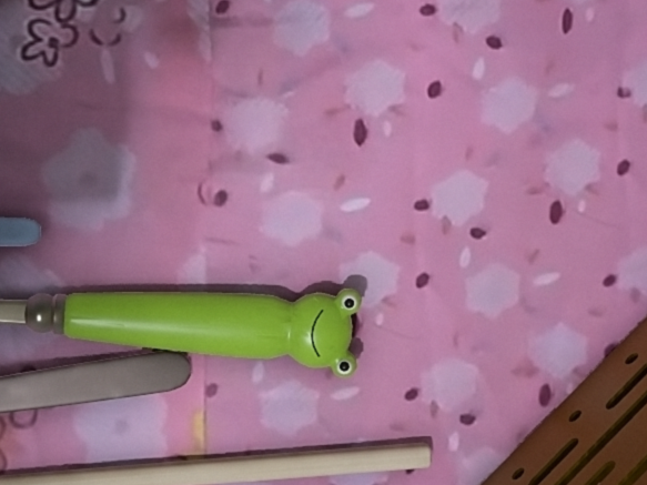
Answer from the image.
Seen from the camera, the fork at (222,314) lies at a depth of 243 millimeters.
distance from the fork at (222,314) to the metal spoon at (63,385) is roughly 46 millimeters
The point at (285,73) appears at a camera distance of 253 millimeters.
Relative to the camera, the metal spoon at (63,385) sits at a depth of 243 millimeters.
